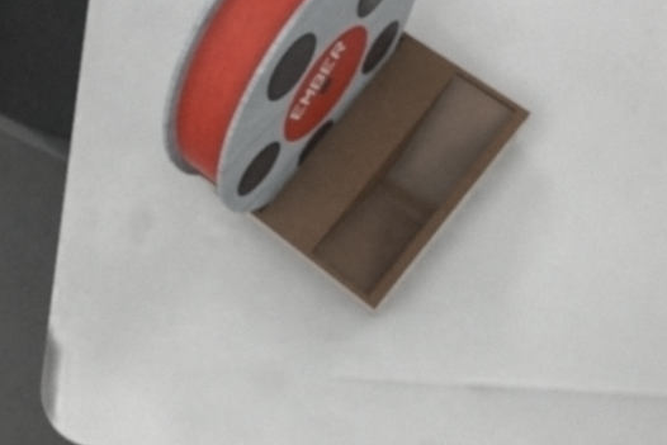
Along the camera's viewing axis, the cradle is 43.3 centimetres out.
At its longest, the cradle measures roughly 15.5 centimetres.
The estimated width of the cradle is 9.2 centimetres.
